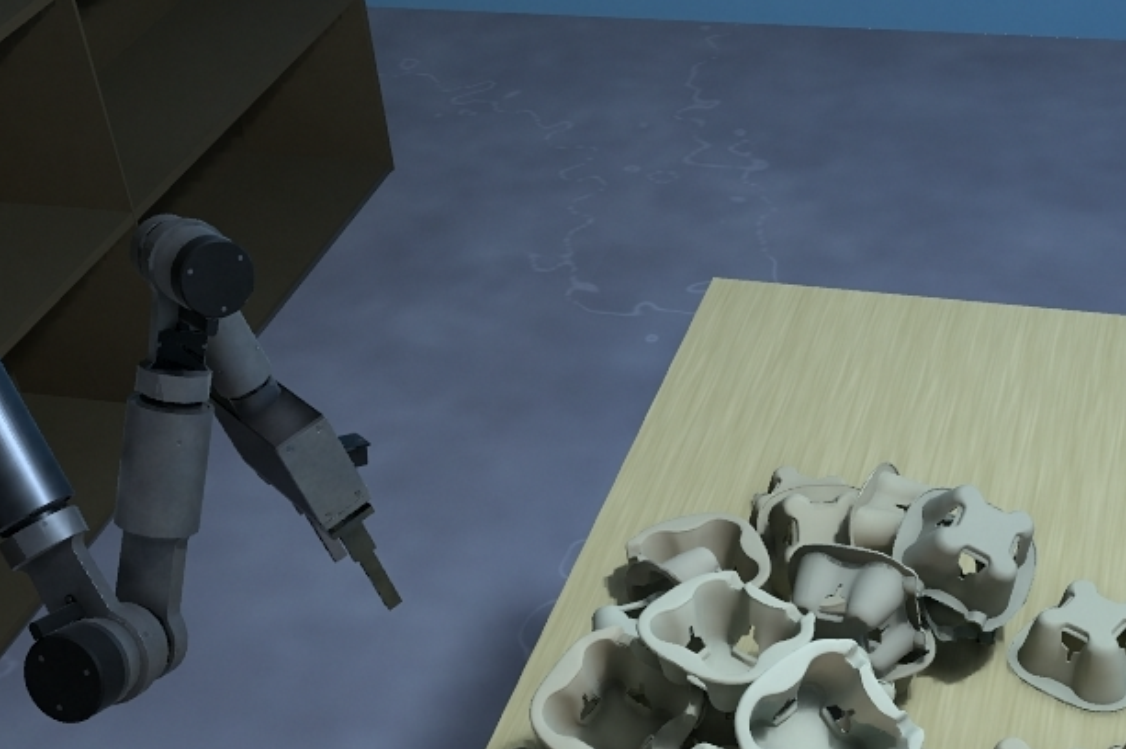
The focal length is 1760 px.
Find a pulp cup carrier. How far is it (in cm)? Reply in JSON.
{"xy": [992, 531], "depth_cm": 130.5}
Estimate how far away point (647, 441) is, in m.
1.635
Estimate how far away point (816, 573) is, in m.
1.292
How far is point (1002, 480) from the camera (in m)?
1.540
